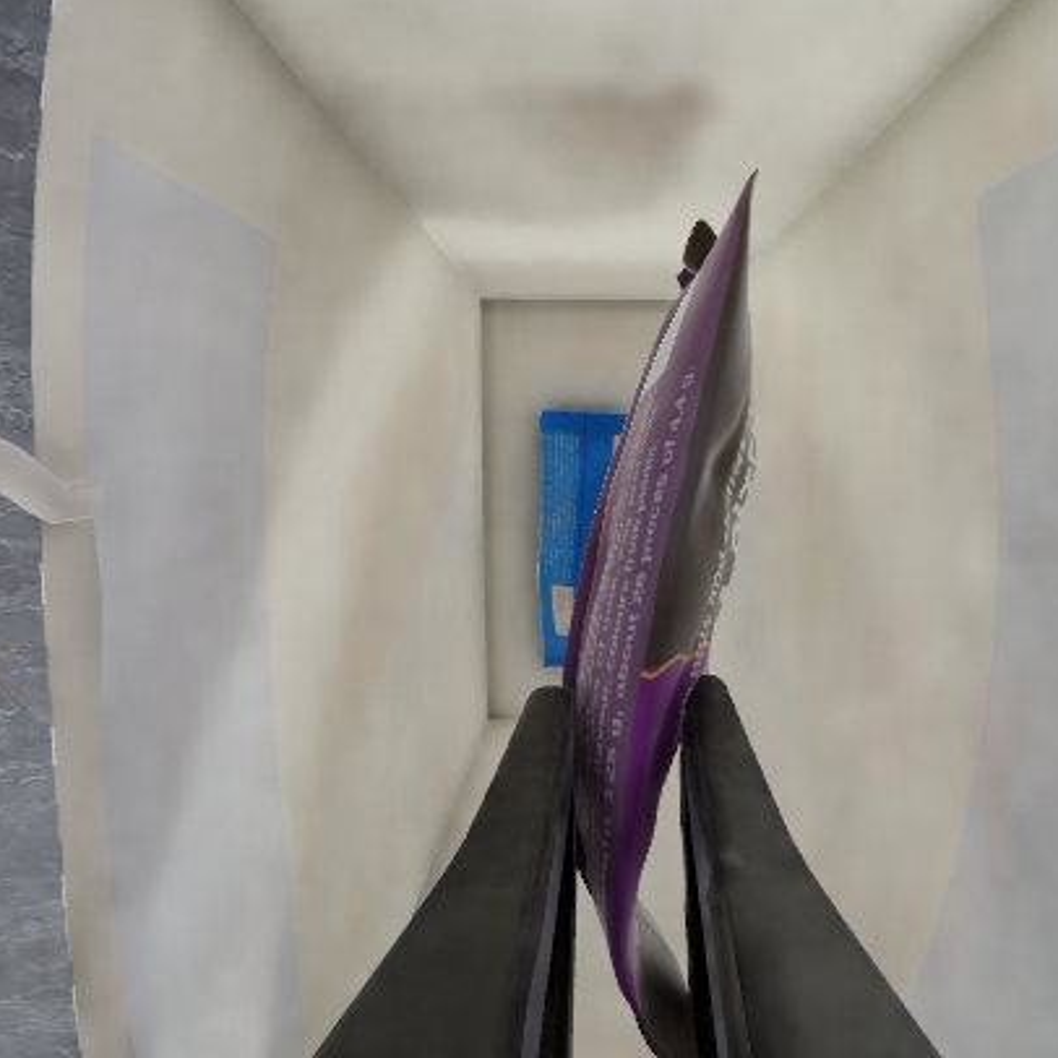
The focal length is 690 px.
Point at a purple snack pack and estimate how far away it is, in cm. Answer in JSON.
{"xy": [663, 644], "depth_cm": 8.2}
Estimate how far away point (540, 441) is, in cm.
34.0
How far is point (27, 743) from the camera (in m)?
0.340
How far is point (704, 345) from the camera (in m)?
0.091
